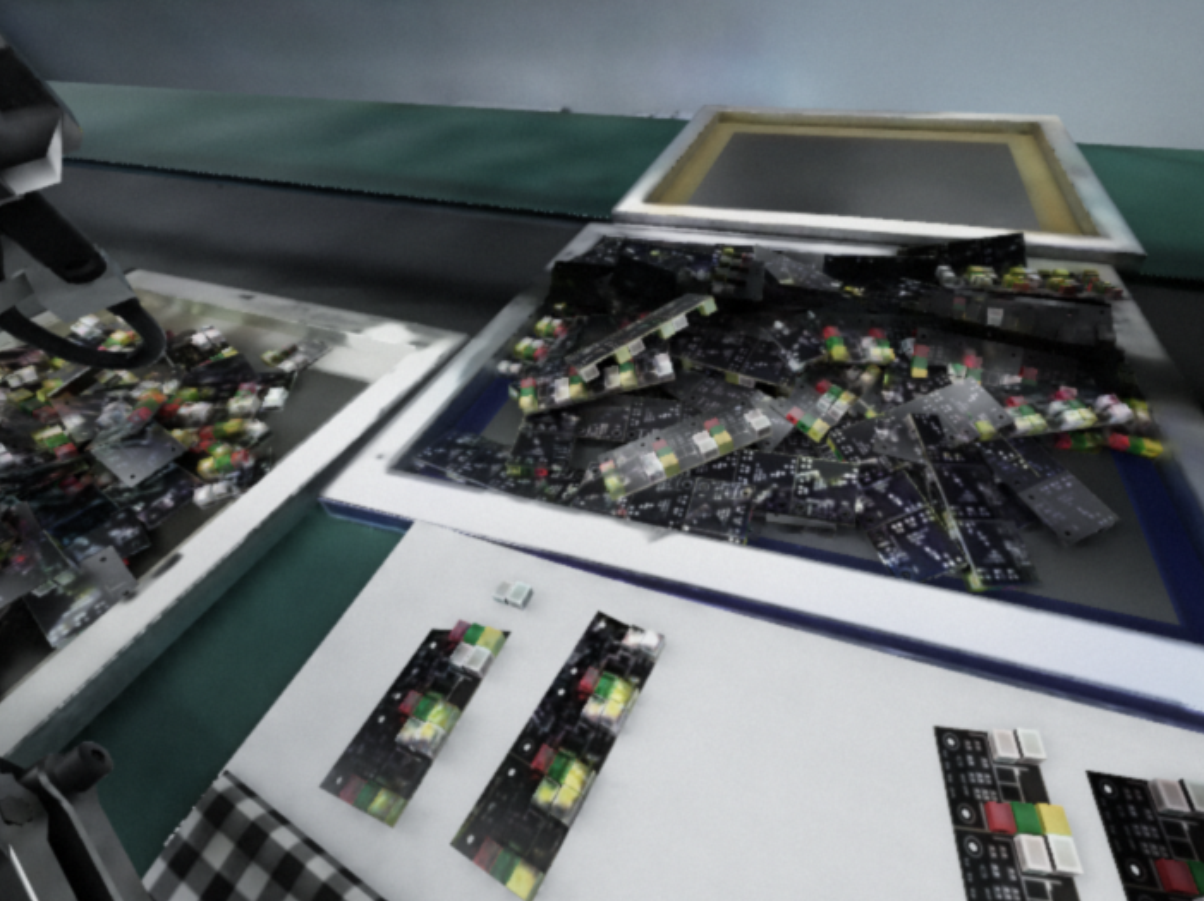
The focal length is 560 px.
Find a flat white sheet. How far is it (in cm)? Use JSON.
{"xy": [739, 755], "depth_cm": 23.6}
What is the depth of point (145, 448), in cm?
36.3
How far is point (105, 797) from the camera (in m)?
0.241
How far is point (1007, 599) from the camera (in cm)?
29.0
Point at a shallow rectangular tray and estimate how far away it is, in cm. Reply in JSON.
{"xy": [751, 182], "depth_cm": 71.6}
